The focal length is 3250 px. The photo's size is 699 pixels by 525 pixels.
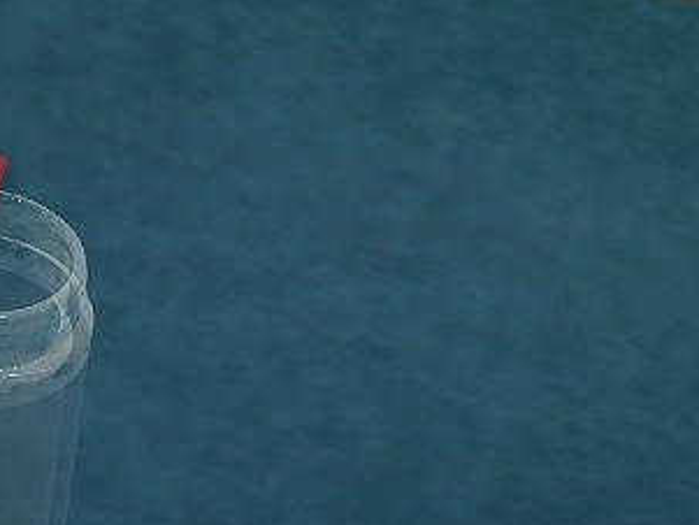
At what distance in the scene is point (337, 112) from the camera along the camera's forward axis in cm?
129.4

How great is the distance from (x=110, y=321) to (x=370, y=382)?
96mm

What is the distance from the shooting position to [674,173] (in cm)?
129.8

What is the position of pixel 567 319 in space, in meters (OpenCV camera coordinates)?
(0.081, 0.021, 1.210)

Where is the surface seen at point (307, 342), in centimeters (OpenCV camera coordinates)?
(-1.5, 2.9, 117.3)

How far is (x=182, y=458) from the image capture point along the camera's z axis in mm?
1111

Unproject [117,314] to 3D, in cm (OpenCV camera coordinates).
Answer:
(-8.4, 1.9, 116.8)

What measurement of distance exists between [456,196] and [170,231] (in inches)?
4.69

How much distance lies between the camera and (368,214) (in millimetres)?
1242

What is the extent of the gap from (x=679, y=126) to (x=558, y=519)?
260mm

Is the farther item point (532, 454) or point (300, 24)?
point (300, 24)

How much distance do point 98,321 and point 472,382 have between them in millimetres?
136

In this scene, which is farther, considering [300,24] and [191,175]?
[300,24]

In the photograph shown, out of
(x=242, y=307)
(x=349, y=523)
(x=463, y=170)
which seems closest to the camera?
(x=349, y=523)

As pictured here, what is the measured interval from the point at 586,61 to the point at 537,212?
0.378 feet

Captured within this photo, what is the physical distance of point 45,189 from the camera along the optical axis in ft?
4.008

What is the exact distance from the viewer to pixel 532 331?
120.1 centimetres

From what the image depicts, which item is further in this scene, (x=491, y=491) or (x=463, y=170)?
(x=463, y=170)

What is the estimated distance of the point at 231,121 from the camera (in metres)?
1.277

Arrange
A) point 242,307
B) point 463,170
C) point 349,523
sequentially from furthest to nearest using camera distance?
point 463,170 > point 242,307 > point 349,523

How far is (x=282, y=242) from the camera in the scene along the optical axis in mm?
1219

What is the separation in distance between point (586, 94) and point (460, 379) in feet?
0.674

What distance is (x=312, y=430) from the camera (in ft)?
3.722
